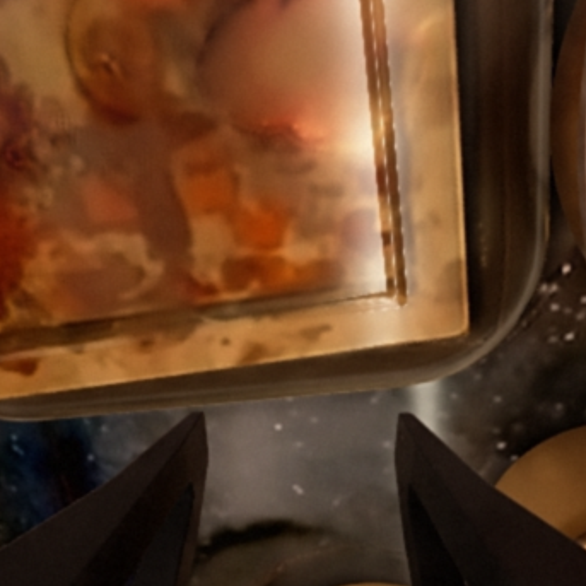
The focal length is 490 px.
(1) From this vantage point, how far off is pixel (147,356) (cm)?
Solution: I'd say 19.4 centimetres.
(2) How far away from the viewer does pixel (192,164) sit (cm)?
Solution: It's about 17.2 centimetres away.
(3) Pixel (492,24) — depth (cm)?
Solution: The depth is 17.4 centimetres.
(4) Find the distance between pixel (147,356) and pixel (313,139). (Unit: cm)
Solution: About 10.4 centimetres.
